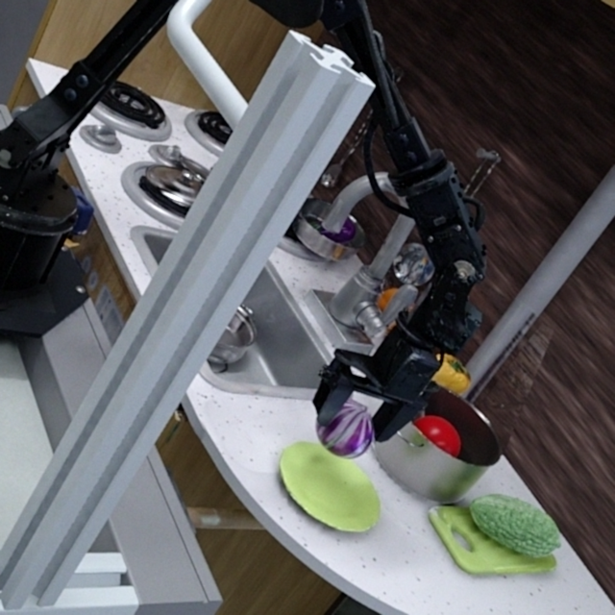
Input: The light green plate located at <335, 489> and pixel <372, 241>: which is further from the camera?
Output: Pixel <372, 241>
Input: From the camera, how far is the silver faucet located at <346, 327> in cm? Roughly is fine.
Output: ~102 centimetres
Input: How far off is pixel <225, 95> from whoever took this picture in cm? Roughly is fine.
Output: ~43 centimetres
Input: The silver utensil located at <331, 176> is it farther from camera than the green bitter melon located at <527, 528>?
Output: Yes
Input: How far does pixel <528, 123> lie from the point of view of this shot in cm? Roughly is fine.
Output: ~104 centimetres
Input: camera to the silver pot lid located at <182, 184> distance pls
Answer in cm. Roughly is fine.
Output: ~106 centimetres
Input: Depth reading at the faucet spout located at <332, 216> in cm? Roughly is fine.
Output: ~94 centimetres
